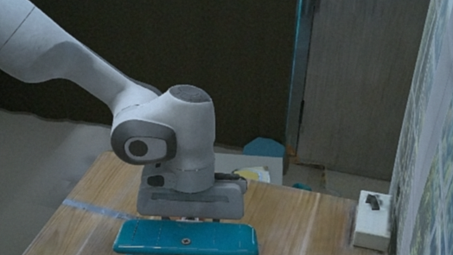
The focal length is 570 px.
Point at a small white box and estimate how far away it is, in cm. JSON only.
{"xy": [377, 223], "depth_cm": 120.7}
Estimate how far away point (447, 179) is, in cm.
60.8
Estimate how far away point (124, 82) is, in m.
1.017
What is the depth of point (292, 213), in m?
1.300
